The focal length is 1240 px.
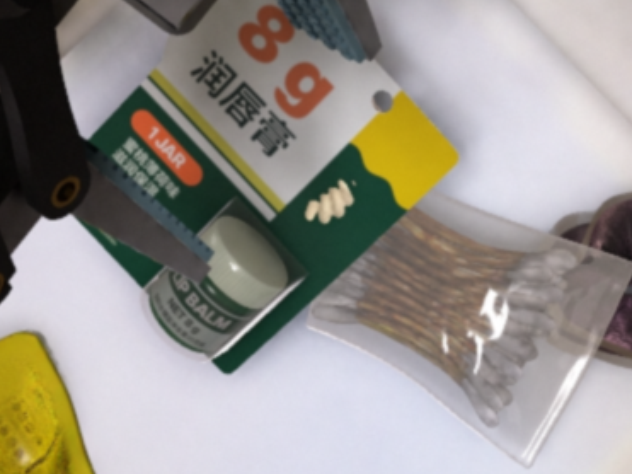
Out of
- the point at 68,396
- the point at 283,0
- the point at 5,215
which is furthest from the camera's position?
the point at 68,396

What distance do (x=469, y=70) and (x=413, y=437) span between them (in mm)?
127

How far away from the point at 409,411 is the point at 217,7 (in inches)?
5.83

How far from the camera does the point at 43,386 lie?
1.355ft

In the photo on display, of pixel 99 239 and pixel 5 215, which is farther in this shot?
pixel 99 239

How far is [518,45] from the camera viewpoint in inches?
16.88

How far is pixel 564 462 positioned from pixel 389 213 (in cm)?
11.1

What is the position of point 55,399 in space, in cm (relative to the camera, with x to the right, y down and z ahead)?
(-8.5, 5.3, 41.4)

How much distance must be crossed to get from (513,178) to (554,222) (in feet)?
0.069

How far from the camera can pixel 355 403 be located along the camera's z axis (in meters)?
0.420

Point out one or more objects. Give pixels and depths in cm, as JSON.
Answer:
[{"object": "cotton swab pack", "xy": [481, 299], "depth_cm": 38.1}]

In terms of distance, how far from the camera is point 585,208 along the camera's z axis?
0.427 metres

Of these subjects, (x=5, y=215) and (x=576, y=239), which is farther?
(x=576, y=239)

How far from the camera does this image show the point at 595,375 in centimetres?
42.4

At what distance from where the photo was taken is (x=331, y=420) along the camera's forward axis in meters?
0.420

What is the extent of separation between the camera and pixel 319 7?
262 mm

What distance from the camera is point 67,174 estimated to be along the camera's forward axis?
8.28 inches

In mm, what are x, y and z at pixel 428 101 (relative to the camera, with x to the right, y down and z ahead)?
(39, -47, 427)
